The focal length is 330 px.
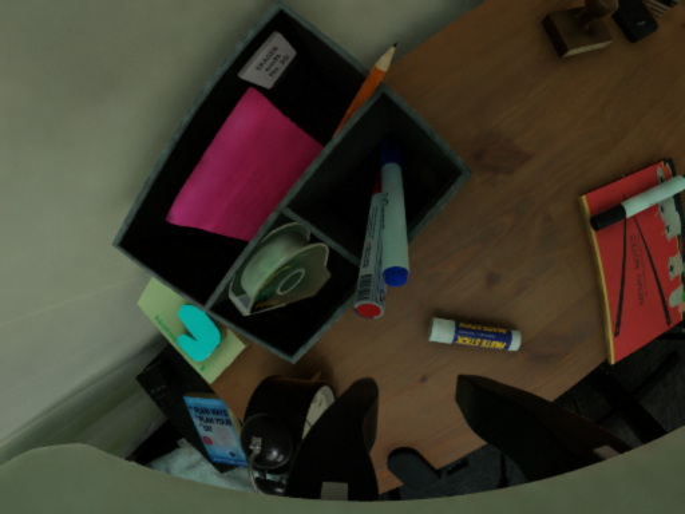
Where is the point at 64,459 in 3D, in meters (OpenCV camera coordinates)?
(-0.053, 0.039, 0.038)

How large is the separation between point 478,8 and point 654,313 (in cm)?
35.1

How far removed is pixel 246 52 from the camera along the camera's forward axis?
0.484 feet

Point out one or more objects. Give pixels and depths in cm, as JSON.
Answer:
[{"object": "blue ended marker", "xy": [396, 241], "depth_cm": 18.4}, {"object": "black rounded slab", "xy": [418, 477], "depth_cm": 30.0}]

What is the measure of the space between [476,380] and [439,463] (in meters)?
0.258

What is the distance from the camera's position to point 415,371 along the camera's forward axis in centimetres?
29.1

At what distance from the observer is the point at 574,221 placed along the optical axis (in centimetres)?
24.3

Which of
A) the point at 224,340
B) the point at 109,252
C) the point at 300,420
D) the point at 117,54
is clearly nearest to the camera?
the point at 117,54

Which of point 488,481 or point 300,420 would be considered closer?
point 300,420

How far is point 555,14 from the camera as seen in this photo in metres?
0.192

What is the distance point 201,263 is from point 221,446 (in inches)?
26.87

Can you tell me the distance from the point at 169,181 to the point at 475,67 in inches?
10.20

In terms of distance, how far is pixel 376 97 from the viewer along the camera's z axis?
0.528 feet

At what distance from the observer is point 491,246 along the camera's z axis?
26.1cm

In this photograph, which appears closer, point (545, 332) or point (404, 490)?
point (545, 332)

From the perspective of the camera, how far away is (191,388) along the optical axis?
2.308ft

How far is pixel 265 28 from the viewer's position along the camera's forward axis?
141 millimetres

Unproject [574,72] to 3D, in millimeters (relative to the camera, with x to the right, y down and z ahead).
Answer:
(217, -172, 218)
